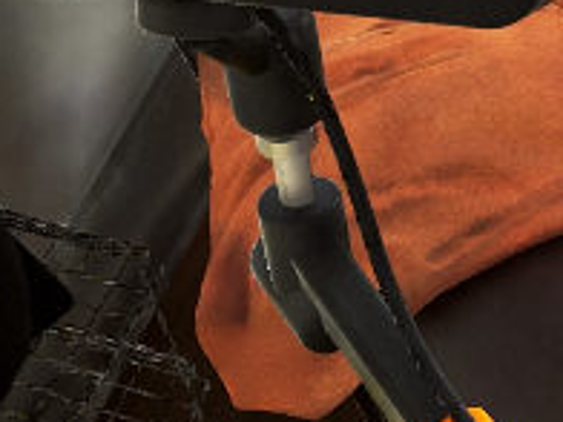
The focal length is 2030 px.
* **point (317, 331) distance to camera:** 0.5 m
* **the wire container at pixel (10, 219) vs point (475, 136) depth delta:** 0.5 m
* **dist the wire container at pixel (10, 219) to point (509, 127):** 0.6 m
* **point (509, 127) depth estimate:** 1.0 m
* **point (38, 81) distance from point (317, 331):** 1.3 m
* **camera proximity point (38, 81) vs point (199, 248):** point (38, 81)
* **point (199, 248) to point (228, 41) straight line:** 1.6 m
